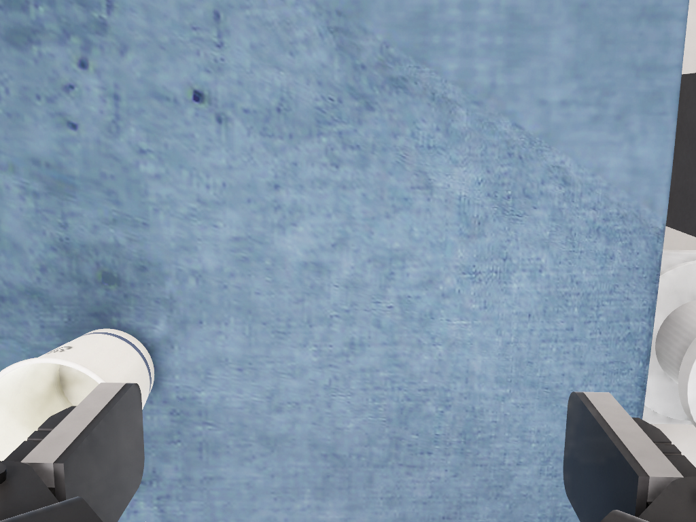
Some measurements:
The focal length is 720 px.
Question: Let me know the depth of the spot at pixel column 586, row 157.
Answer: 39.7 centimeters

Question: i need the depth for the spot at pixel column 455, row 292
Answer: 41.3 centimeters

Question: In the actual world, the spot at pixel column 669, row 252 is how far from the spot at pixel column 455, row 292?
Answer: 63.2 centimeters

